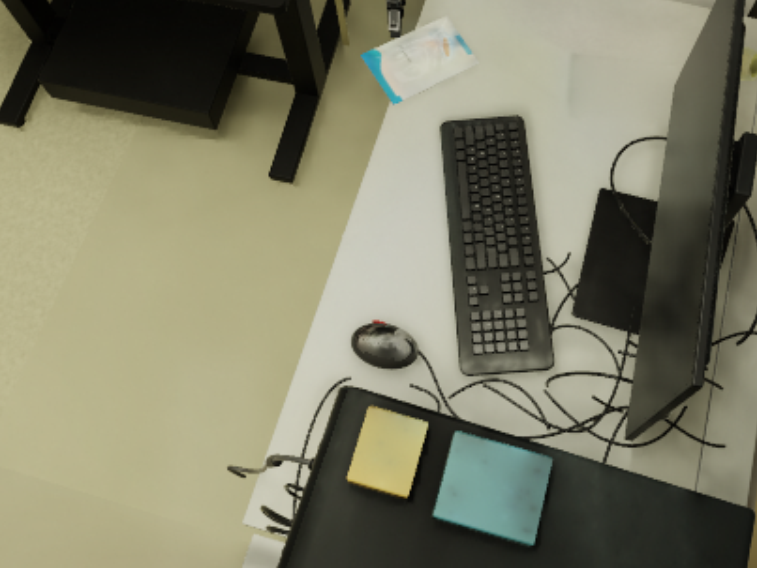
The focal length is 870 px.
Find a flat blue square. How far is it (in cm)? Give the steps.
Location: (487, 489)
Opposite edges: (443, 474), (542, 502)
Size in the image = √((542 − 443)² + (502 − 474)²) = 103 px
Physical size ≈ 10.3 cm
Distance from the camera = focal length × physical size ÷ size in the image = 870 × 10.3 ÷ 103 = 87.0 cm
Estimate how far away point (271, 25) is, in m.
2.60
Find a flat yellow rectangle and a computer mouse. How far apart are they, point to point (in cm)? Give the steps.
Flat yellow rectangle: pixel (399, 448), depth ≈ 89.6 cm
Computer mouse: pixel (365, 341), depth ≈ 142.3 cm
Difference in the image plane ≈ 8.4 cm
Depth difference = 142.3 − 89.6 = 52.7 cm
Total distance = √(difference in the image plane² + depth difference²) = √(8.4² + 52.7²) = 53.4 cm
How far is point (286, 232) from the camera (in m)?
2.33
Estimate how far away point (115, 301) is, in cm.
226.1
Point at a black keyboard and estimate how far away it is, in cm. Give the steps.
Location: (487, 264)
Opposite edges: (486, 118), (507, 374)
Size in the image = √((507 − 486)² + (374 − 118)²) = 257 px
Physical size ≈ 47.5 cm
Distance from the camera = focal length × physical size ÷ size in the image = 870 × 47.5 ÷ 257 = 160.8 cm
